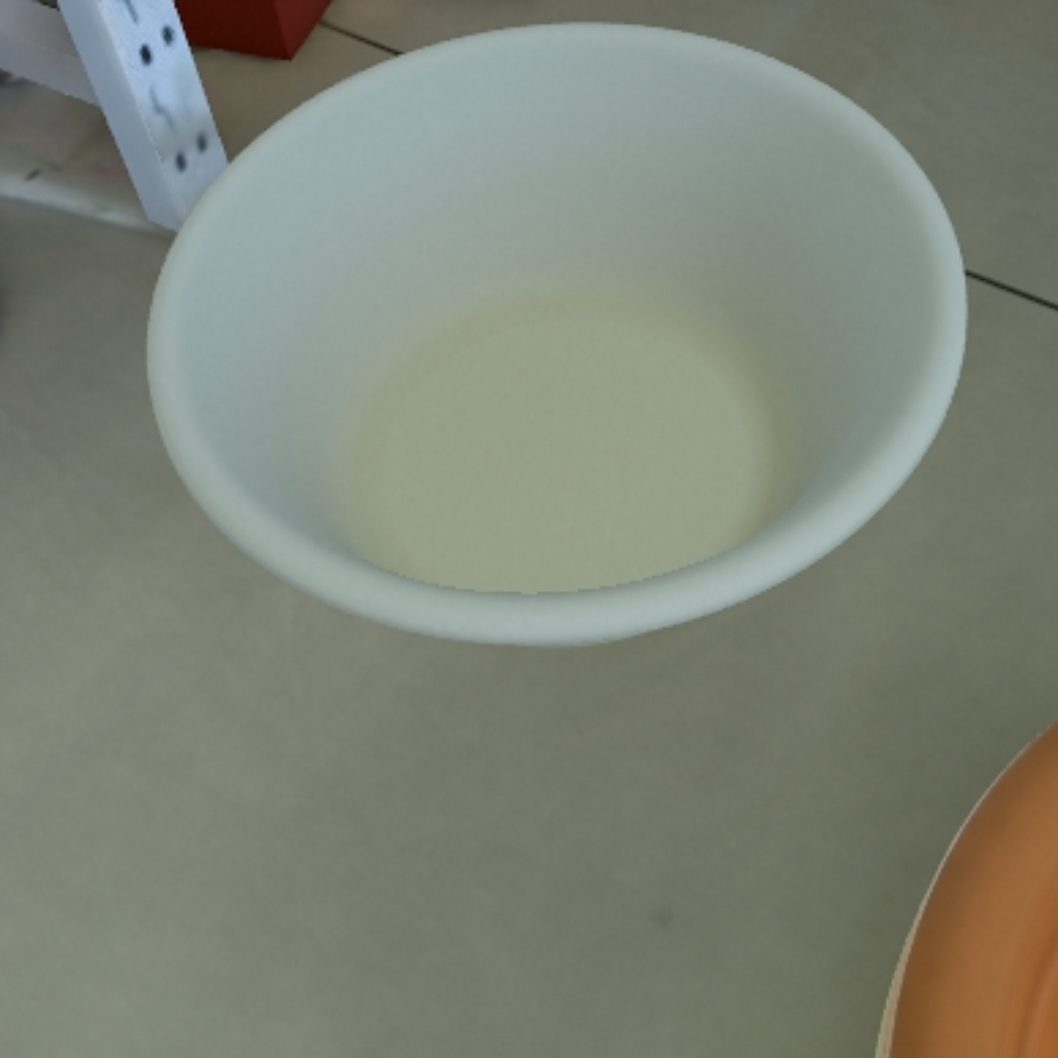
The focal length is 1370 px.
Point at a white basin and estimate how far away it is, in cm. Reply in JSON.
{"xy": [576, 233], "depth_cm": 61.6}
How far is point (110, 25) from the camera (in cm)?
58.7
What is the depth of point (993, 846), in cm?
32.9
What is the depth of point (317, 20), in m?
0.78
